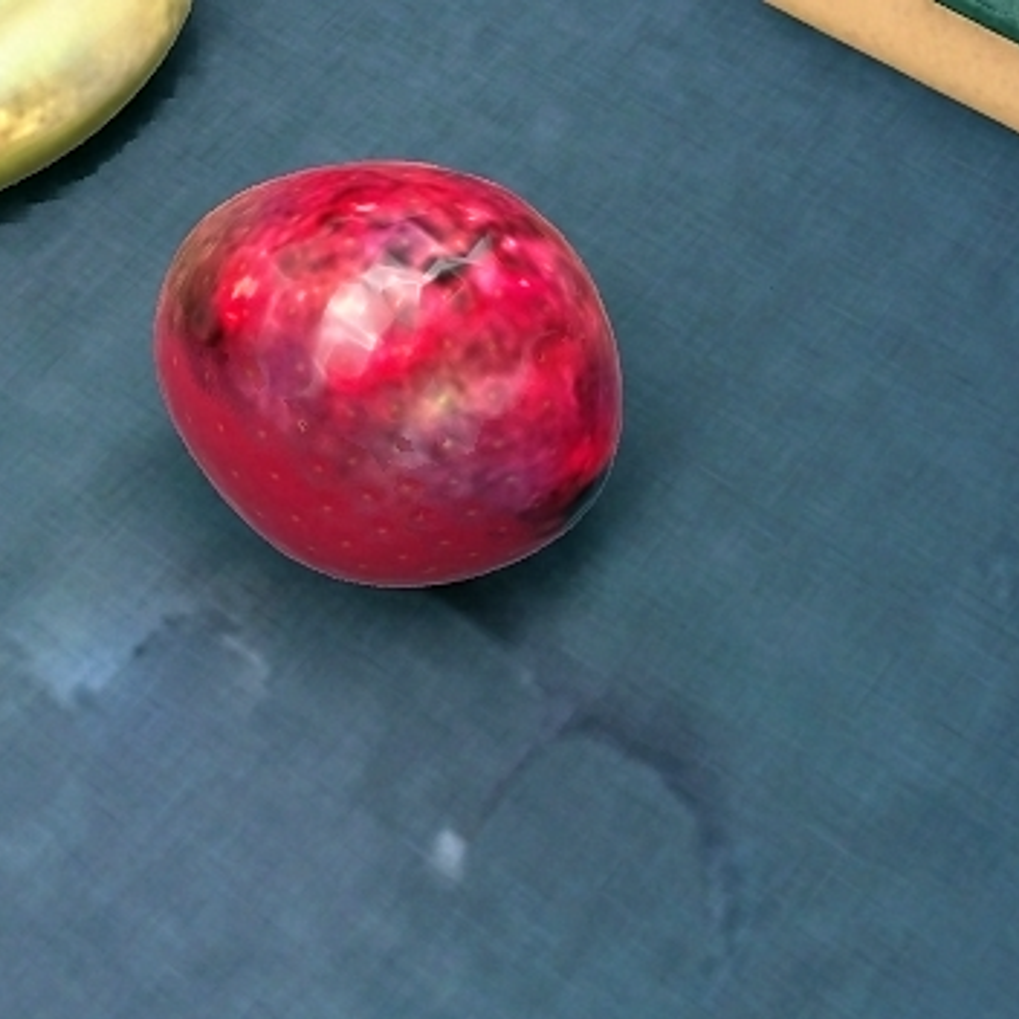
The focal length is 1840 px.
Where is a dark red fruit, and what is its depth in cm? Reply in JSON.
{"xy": [348, 429], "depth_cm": 30.0}
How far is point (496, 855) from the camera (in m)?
0.329
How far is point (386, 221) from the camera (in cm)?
30.1
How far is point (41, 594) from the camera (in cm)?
35.8
